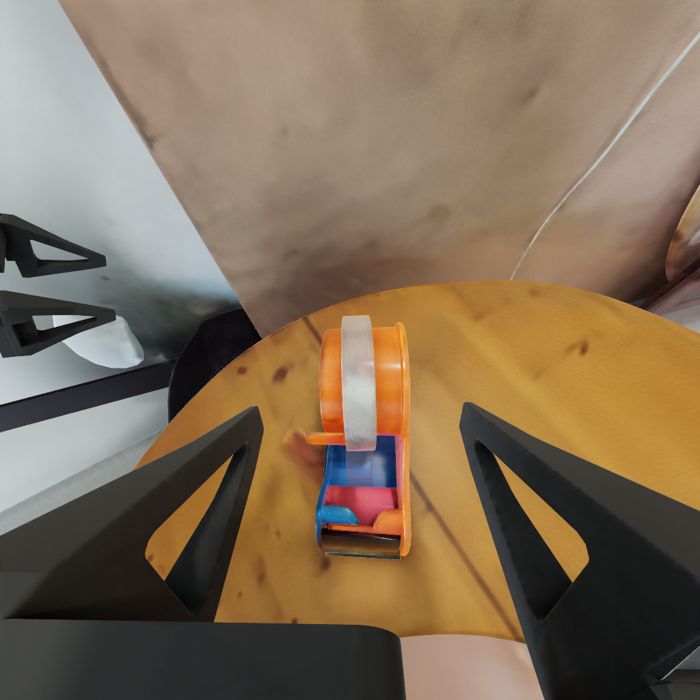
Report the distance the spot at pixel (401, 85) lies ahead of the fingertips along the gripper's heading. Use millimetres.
318 millimetres.
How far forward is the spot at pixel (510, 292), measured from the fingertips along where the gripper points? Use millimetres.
198 millimetres.
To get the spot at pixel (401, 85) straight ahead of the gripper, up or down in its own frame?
Up.
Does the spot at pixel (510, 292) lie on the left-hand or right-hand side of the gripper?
Right.
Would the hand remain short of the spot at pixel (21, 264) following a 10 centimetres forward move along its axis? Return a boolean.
True
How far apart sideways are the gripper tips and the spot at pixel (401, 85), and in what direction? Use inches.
Right 1.8 inches.
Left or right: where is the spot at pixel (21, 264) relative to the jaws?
Left.
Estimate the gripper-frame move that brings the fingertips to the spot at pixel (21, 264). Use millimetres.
Left 369 millimetres, up 20 millimetres and forward 207 millimetres.
